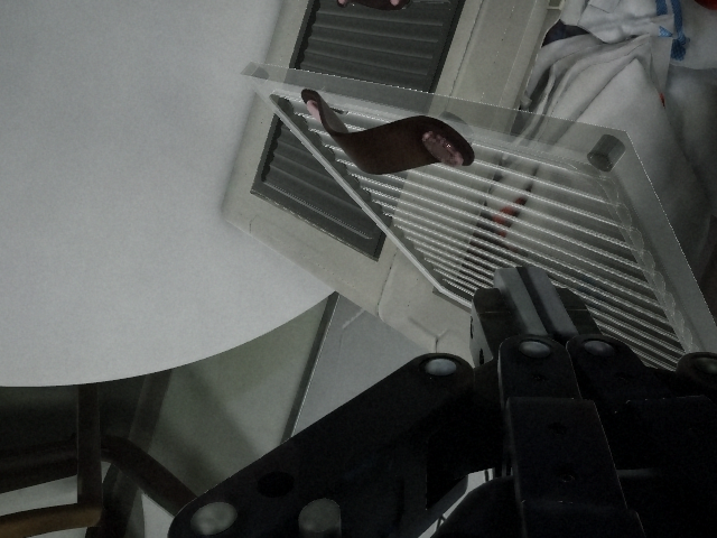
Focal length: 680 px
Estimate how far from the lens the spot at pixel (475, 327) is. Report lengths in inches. 5.9
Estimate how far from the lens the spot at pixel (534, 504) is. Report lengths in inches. 3.0
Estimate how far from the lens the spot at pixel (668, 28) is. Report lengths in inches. 17.1
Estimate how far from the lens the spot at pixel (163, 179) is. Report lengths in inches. 24.9
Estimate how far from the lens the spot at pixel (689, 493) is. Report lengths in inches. 3.3
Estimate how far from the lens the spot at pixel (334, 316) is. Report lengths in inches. 39.8
